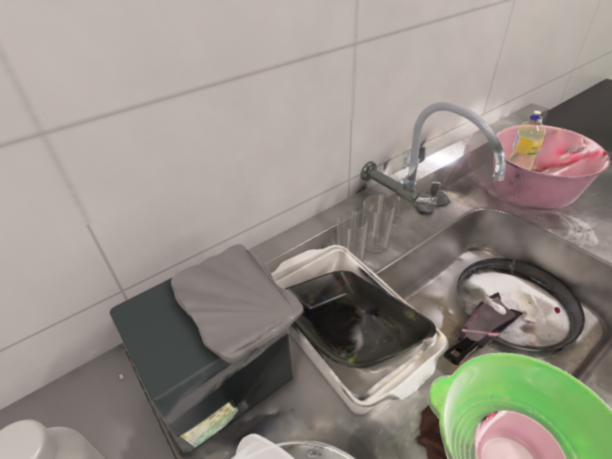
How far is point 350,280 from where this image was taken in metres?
0.858

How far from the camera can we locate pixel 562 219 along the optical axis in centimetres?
104.7

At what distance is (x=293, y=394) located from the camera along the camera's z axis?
0.710m

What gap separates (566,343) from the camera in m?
0.888

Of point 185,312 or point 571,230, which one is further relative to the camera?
point 571,230

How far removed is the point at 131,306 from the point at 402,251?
631 mm

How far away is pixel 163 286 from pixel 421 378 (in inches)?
17.91

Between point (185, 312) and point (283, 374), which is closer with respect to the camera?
point (185, 312)

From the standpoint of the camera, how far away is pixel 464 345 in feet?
2.792

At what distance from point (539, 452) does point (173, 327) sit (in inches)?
23.47

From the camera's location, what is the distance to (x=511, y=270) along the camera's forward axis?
3.582ft

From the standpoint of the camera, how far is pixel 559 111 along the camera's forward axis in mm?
1516

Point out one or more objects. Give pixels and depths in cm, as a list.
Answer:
- metal tap [406,189]: 91.2 cm
- small pink bowl [532,430]: 60.7 cm
- black frying pan [532,336]: 91.1 cm
- black rectangular tray [374,336]: 72.5 cm
- steel sink [466,230]: 112.6 cm

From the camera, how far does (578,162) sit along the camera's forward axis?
1110mm

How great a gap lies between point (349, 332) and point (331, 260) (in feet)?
0.610

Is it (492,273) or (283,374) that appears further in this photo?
(492,273)

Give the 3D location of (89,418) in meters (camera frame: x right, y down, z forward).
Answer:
(-0.374, 0.327, 0.678)

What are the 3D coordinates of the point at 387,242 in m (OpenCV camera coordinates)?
(0.210, 0.034, 1.006)
